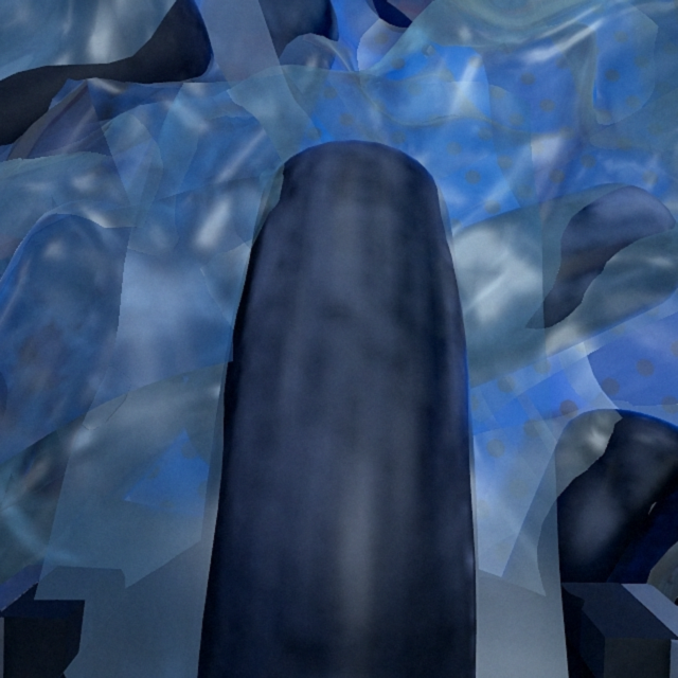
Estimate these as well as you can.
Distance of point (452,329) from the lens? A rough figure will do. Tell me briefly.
The camera is separated from point (452,329) by 8 cm.
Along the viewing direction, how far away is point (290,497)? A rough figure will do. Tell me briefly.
Point (290,497) is at a depth of 7 cm.
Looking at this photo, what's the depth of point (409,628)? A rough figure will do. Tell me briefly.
Measured from the camera, point (409,628) is 6 cm away.
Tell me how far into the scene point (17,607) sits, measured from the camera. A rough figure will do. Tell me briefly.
Point (17,607) is at a depth of 7 cm.
